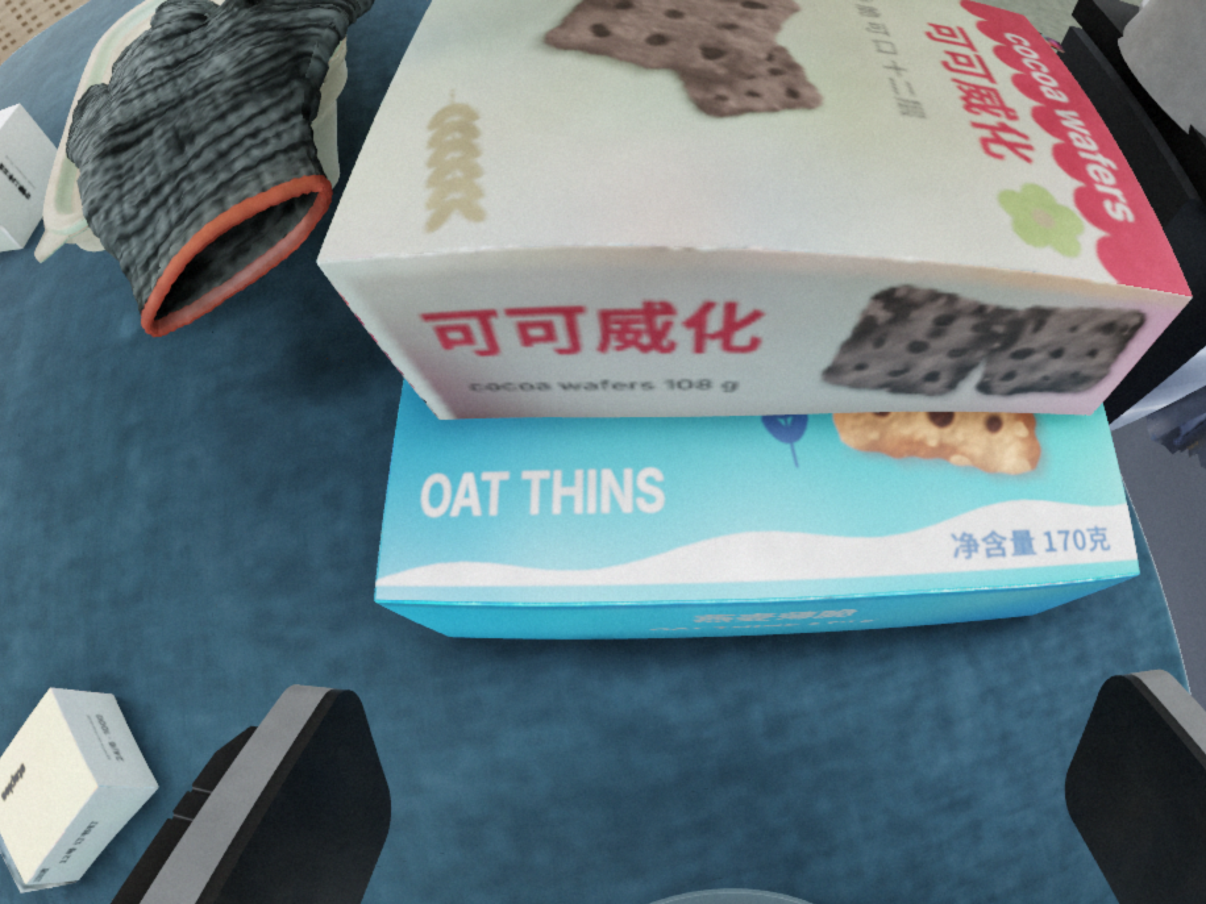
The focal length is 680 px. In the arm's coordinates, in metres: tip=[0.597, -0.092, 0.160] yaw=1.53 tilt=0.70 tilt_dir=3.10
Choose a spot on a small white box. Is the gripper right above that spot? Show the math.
Small white box: pixel (73, 809)
Where the gripper would land: (702, 725)
Offset right in the picture ≈ -0.175 m
Offset up in the picture ≈ -0.041 m
Picture right, in the arm's axes = (cos(yaw), sin(yaw)) = (cos(1.53), sin(1.53)) = (0.041, 0.999)
Picture up, in the arm's axes = (-sin(yaw), cos(yaw)) = (-0.999, 0.041)
Move = offset right × picture right + offset up × picture up = -0.175 × (0.041, 0.999) + (-0.041) × (-0.999, 0.041) = (0.034, -0.177) m
Goal = tip + move = (0.597, -0.092) + (0.034, -0.177) = (0.631, -0.269) m
Length of the move = √(0.034² + (-0.177)²) = 0.180 m
Lined up (within 0.02 m)? 0.180 ≥ 0.02, so no
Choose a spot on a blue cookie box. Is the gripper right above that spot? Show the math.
Blue cookie box: pixel (731, 499)
Where the gripper would land: (702, 725)
Offset right in the picture ≈ 0.003 m
Offset up in the picture ≈ 0.043 m
Picture right, in the arm's axes = (cos(yaw), sin(yaw)) = (cos(1.53), sin(1.53)) = (0.041, 0.999)
Picture up, in the arm's axes = (-sin(yaw), cos(yaw)) = (-0.999, 0.041)
Move = offset right × picture right + offset up × picture up = 0.003 × (0.041, 0.999) + 0.043 × (-0.999, 0.041) = (-0.043, 0.005) m
Goal = tip + move = (0.597, -0.092) + (-0.043, 0.005) = (0.554, -0.087) m
Length of the move = √((-0.043)² + 0.005²) = 0.043 m
Lined up (within 0.02 m)? 0.043 ≥ 0.02, so no
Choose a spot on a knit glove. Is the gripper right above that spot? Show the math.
Knit glove: pixel (213, 191)
Where the gripper would land: (702, 725)
Offset right in the picture ≈ -0.126 m
Offset up in the picture ≈ 0.121 m
Picture right, in the arm's axes = (cos(yaw), sin(yaw)) = (cos(1.53), sin(1.53)) = (0.041, 0.999)
Picture up, in the arm's axes = (-sin(yaw), cos(yaw)) = (-0.999, 0.041)
Move = offset right × picture right + offset up × picture up = -0.126 × (0.041, 0.999) + 0.121 × (-0.999, 0.041) = (-0.126, -0.121) m
Goal = tip + move = (0.597, -0.092) + (-0.126, -0.121) = (0.471, -0.213) m
Length of the move = √((-0.126)² + (-0.121)²) = 0.175 m
Lined up (within 0.02 m)? 0.175 ≥ 0.02, so no
